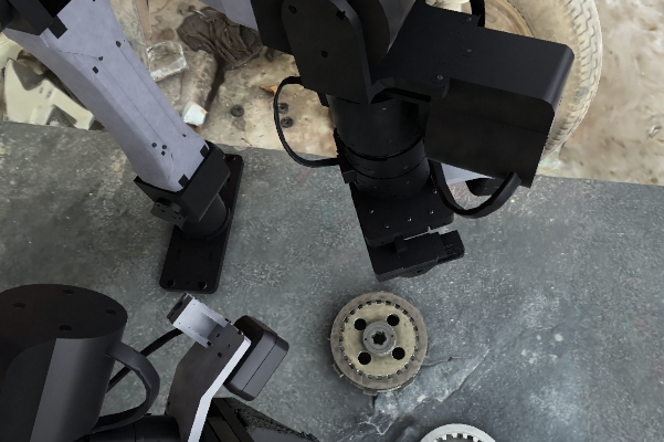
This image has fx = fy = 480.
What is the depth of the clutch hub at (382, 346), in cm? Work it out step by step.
Real span ≈ 8.6 cm
Edge pixels: (353, 310), (400, 369)
Span in the image = √((400 − 353)² + (369 − 310)²) = 75 px
Depth = focal length × real span ÷ span in the image = 480 × 8.6 ÷ 75 = 55.0 cm
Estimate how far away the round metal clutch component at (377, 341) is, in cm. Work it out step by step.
Real span ≈ 11.0 cm
Edge pixels: (344, 374), (413, 306)
Span in the image = √((413 − 344)² + (374 − 306)²) = 97 px
Depth = focal length × real span ÷ span in the image = 480 × 11.0 ÷ 97 = 54.4 cm
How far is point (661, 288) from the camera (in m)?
0.61
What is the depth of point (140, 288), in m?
0.60
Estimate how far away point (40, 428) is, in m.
0.22
